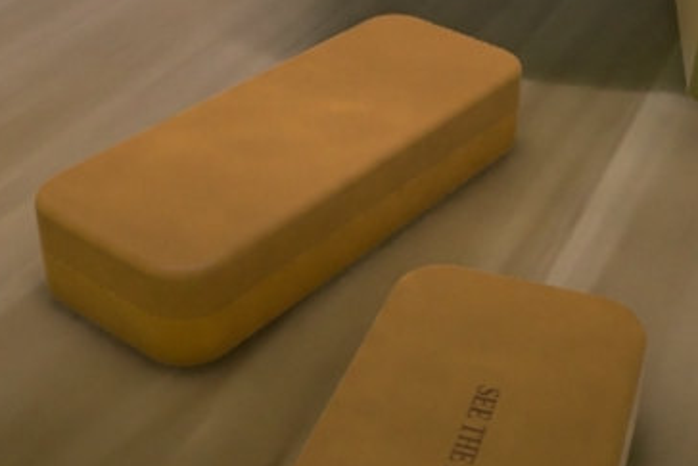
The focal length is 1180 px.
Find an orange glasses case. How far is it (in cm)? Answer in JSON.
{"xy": [351, 121], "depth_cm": 37.0}
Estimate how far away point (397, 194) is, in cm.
36.7
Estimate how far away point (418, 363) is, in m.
0.28
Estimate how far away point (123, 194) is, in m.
0.33
